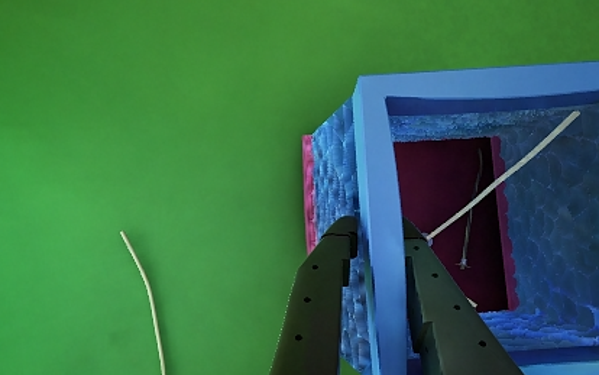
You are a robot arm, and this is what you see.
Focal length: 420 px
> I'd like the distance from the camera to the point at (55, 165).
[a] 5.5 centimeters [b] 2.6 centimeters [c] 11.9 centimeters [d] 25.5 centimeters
[d] 25.5 centimeters
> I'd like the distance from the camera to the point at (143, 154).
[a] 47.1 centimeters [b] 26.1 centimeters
[b] 26.1 centimeters
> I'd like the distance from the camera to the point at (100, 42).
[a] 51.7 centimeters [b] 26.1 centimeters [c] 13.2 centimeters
[b] 26.1 centimeters
